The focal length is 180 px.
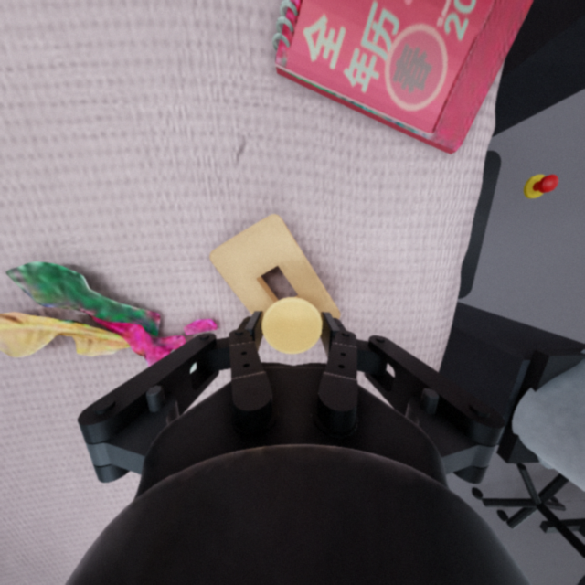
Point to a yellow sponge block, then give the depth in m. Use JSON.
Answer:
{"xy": [242, 250], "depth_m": 0.158}

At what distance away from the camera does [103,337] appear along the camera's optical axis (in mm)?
185

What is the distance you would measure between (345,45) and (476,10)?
0.100 metres

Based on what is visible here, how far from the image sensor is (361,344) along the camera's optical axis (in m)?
0.111

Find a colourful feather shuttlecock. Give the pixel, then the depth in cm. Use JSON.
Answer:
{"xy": [57, 285], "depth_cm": 17.1}

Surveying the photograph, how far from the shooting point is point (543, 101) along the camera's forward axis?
0.956 ft

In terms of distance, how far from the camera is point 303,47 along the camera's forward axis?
140 millimetres

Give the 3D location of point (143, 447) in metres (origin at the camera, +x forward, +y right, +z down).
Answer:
(0.056, -0.045, 0.047)

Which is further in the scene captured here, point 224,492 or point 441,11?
point 441,11

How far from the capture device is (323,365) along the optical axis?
0.087 metres

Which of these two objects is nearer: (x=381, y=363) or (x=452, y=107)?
(x=381, y=363)

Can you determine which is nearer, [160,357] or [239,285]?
[239,285]

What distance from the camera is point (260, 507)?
0.020 metres

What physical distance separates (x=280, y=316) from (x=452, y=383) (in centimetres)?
11.9

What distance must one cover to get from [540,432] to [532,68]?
456mm

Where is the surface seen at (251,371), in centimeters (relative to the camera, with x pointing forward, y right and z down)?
(7.1, -1.6, 3.0)

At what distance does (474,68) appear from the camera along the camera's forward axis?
0.149m

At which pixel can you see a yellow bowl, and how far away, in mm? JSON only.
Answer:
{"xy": [291, 329], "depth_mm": 169}

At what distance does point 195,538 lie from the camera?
1.9 centimetres

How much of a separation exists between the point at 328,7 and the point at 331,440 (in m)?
0.264
